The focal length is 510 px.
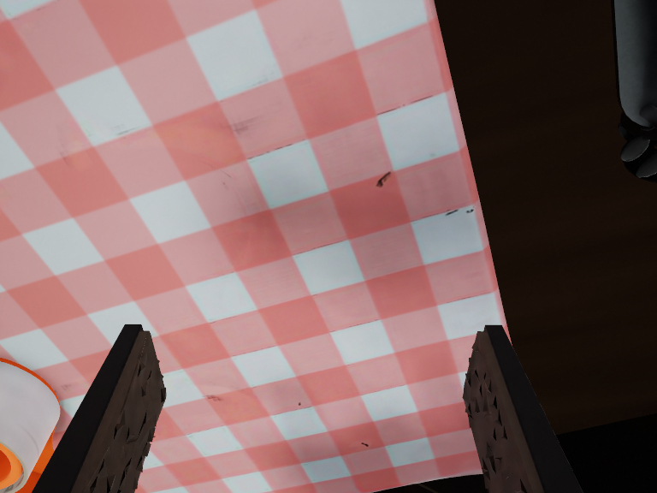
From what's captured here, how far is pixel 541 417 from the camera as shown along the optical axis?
0.103 m

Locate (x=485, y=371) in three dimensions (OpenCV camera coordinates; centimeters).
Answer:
(3.6, 2.8, 11.7)

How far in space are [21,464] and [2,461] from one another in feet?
0.147

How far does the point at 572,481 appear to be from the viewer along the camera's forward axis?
92 millimetres

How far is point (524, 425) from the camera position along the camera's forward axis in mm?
102

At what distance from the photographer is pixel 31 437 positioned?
0.308 metres

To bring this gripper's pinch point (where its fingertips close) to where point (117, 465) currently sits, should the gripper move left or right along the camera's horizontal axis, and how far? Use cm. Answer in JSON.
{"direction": "left", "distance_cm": 4.0}

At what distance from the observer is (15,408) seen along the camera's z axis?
0.999 feet

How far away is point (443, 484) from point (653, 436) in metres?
0.594

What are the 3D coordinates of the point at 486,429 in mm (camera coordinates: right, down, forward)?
(36, 41, 117)

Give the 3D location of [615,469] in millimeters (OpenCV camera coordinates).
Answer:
(708, 550, 1270)

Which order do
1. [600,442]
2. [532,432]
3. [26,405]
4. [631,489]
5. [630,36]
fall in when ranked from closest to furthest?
1. [532,432]
2. [26,405]
3. [630,36]
4. [631,489]
5. [600,442]

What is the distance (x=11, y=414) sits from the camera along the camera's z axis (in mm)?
301

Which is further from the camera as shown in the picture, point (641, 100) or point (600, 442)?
point (600, 442)

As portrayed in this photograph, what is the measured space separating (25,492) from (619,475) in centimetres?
133.8

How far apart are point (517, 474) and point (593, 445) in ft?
4.839

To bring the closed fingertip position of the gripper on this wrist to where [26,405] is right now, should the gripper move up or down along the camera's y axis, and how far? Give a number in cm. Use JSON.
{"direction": "down", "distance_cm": 6.6}

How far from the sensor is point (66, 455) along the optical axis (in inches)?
3.79

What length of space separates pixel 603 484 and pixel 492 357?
141.4cm

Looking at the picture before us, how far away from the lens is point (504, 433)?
10.4cm

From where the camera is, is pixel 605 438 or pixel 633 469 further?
pixel 605 438

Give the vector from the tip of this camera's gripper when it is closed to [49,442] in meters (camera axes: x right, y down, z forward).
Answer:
(-0.194, 0.109, 0.233)

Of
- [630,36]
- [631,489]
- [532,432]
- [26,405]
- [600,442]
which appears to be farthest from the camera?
[600,442]

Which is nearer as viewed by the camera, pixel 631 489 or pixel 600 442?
pixel 631 489

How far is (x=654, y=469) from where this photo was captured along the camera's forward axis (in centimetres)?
123.7

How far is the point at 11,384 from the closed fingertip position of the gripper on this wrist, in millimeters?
264
